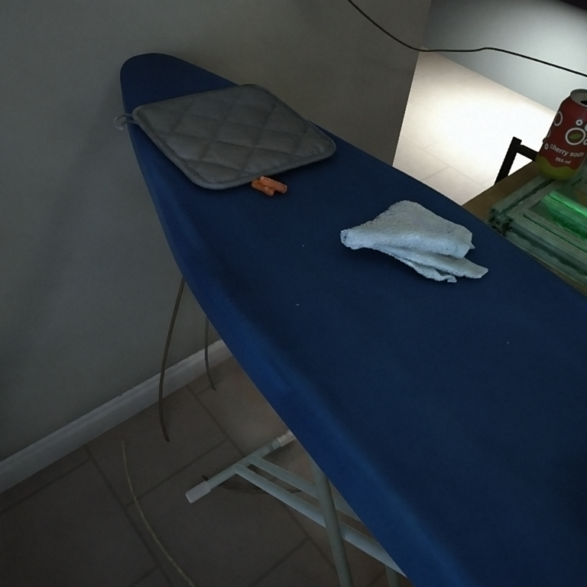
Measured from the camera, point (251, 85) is 0.827 metres away.
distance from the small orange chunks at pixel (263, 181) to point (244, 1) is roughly 0.470 metres
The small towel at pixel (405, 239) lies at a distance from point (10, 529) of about 1.162 metres.
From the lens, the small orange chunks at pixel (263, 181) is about 0.651 metres away.
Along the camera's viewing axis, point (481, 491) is 0.423 metres out.
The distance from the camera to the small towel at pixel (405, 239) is 0.568 metres.
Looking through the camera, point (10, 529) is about 1.241 metres away.
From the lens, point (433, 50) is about 1.237 metres away.
